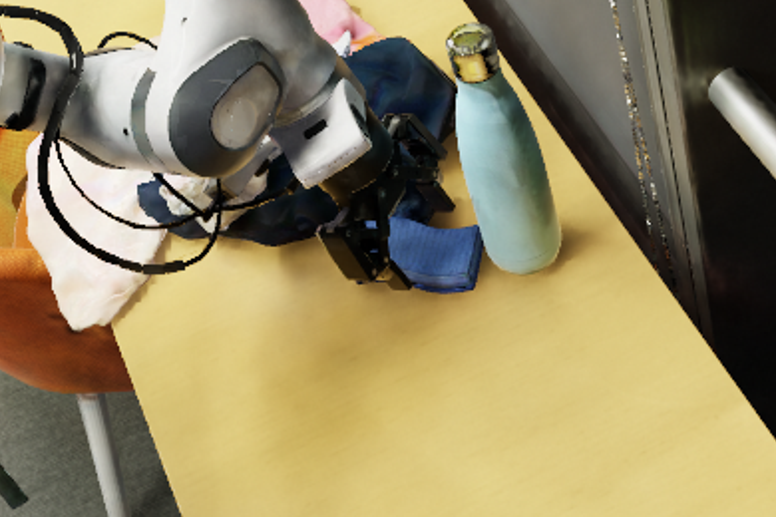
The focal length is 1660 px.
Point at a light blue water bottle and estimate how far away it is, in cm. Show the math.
Location: (492, 166)
Opposite edges: (465, 182), (544, 163)
Apparent span = √((544 − 465)² + (182 − 163)²) = 81 px
Physical span ≈ 6.9 cm
Depth = focal length × physical span / apparent span = 1660 × 6.9 / 81 = 141.4 cm
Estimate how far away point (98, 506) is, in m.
2.340
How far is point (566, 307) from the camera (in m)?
1.455
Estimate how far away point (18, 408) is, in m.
2.485
